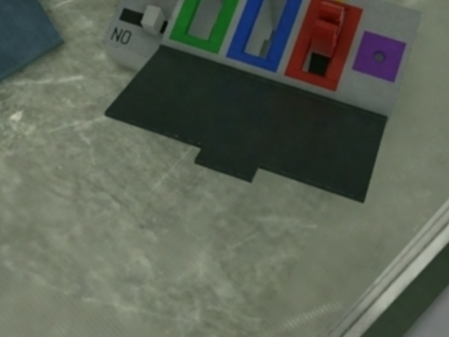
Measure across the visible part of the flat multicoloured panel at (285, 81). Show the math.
Real size ≈ 25.3 cm
Edges: (107, 29), (391, 113)
Size in pixels = √((391 − 107)² + (113 − 29)²) = 296 px
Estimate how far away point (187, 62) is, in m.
0.564
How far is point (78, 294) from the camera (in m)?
0.623
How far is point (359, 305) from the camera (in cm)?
63.0
